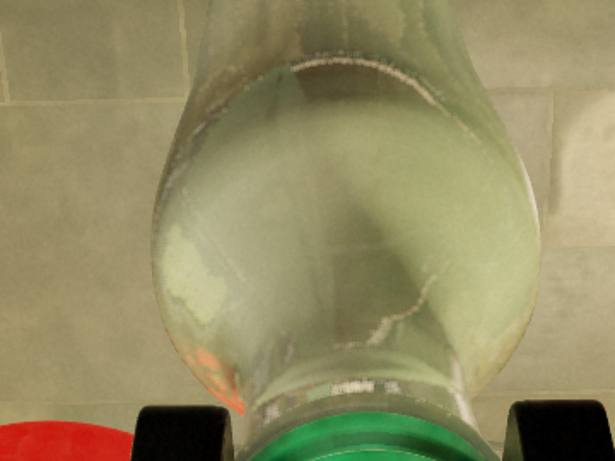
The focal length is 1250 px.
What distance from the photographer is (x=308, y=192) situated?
134 millimetres

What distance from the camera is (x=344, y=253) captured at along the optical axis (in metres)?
0.128

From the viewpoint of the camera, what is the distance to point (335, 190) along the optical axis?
0.133 meters

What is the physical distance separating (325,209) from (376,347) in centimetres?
2.2

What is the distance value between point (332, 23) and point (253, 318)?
0.165 feet

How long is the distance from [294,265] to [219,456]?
3.6 cm

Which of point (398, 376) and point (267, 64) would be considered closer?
point (398, 376)

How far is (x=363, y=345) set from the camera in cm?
11.5

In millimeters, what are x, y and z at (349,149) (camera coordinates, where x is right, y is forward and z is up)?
(5, 136, 9)

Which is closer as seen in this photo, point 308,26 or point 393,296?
point 393,296

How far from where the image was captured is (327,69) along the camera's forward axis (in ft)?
0.478

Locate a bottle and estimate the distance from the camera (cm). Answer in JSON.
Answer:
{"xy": [294, 190], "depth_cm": 13.4}

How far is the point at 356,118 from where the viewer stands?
0.453 feet

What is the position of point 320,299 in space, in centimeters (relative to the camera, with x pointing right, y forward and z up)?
(0.1, 12.3, -0.7)

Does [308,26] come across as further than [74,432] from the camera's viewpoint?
No

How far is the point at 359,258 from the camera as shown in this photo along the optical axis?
127 millimetres

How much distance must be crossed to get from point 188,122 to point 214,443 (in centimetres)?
6.7

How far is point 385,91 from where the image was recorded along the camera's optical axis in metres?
0.142
